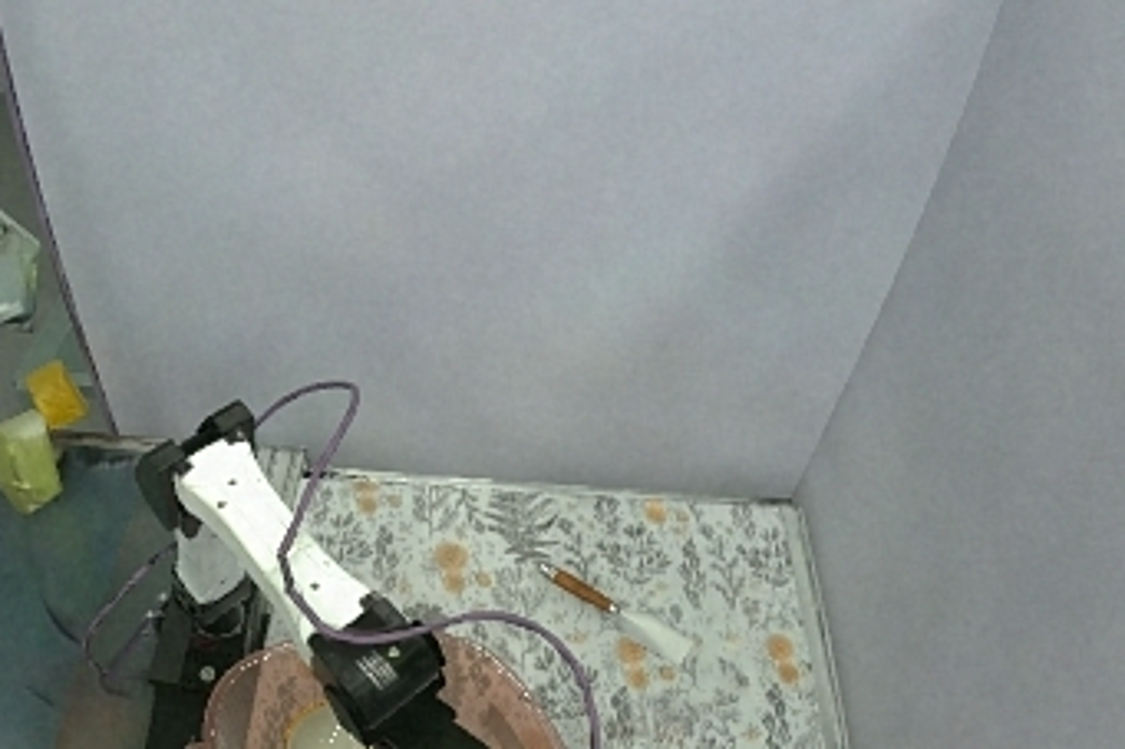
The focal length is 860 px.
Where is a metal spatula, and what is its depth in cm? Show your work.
Pixel: (668, 641)
Opposite edges: (538, 566), (686, 654)
Apparent size = √((686 − 538)² + (654 − 566)²) = 172 px
Real size ≈ 22.5 cm
Distance = focal length × real size ÷ apparent size = 860 × 22.5 ÷ 172 = 112.5 cm
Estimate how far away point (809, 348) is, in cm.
106.2
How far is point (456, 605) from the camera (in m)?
1.08
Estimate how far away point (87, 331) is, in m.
1.12
